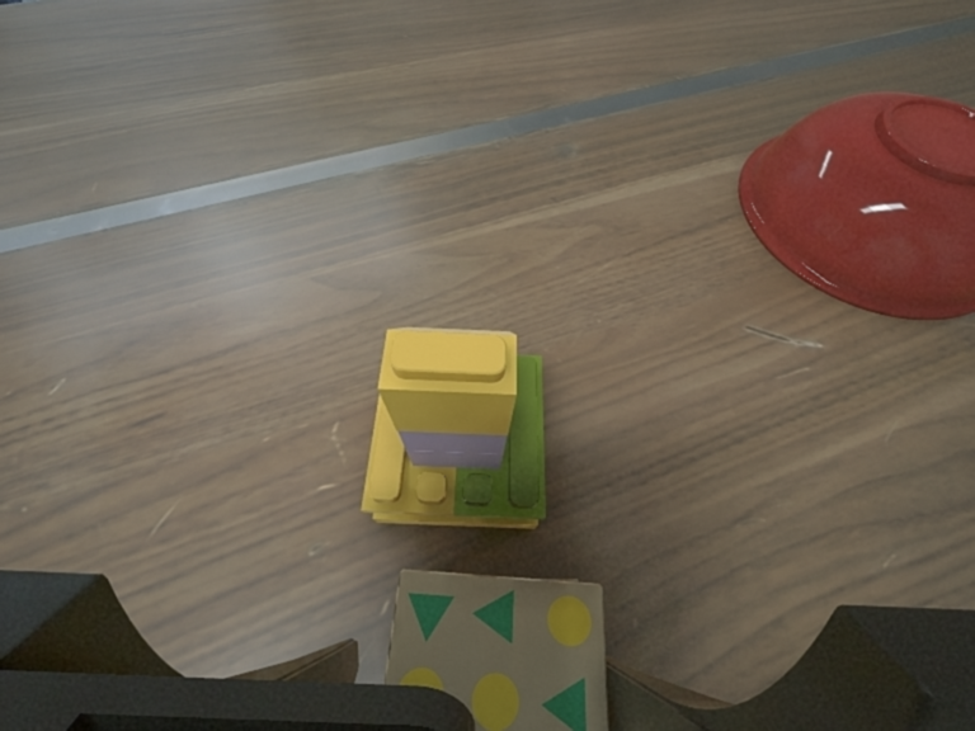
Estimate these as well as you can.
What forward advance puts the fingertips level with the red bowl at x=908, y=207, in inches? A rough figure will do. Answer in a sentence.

To be level with the red bowl at x=908, y=207, the gripper must still advance 5 in.

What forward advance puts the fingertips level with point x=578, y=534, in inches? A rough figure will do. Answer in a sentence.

To be level with point x=578, y=534, the gripper must still advance 2 in.

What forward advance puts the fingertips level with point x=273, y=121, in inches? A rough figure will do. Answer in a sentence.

To be level with point x=273, y=121, the gripper must still advance 9 in.

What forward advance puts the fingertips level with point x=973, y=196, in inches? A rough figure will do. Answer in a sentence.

To be level with point x=973, y=196, the gripper must still advance 5 in.

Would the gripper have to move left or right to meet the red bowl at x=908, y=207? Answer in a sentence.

The lateral correction needed for the red bowl at x=908, y=207 is to the right.

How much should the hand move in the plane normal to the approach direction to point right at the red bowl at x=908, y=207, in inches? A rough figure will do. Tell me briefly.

The gripper should go 8 in right and 5 in up.

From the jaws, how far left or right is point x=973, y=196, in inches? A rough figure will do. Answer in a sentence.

Lining my fingers up with point x=973, y=196 takes a sideways move of 9 in right.

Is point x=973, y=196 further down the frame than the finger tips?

No.

